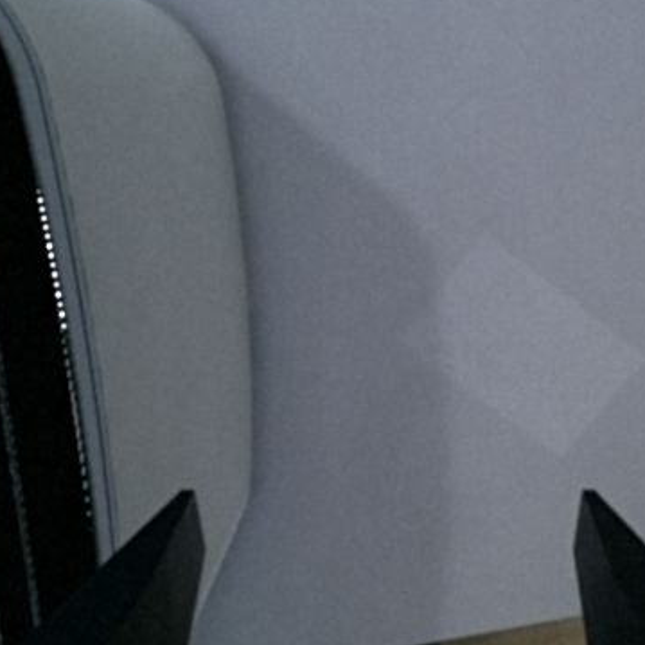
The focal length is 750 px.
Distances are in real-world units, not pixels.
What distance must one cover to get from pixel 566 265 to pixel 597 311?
0.092 feet

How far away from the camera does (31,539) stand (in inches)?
7.87

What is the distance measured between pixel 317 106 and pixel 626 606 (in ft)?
0.965

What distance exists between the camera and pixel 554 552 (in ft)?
1.260

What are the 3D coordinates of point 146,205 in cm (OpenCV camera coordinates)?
(-5.2, -3.6, 23.4)

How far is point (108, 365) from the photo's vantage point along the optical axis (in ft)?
0.669

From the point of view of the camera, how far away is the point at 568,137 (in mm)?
324

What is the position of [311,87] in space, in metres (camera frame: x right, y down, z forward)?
(-0.004, -0.106, 0.331)

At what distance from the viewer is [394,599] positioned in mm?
401

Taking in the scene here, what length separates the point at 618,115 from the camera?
12.55 inches

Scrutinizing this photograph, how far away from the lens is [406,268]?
0.350 metres

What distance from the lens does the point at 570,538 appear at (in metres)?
0.381

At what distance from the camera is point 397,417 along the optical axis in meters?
0.372

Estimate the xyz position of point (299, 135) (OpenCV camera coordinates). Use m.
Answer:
(-0.009, -0.086, 0.338)
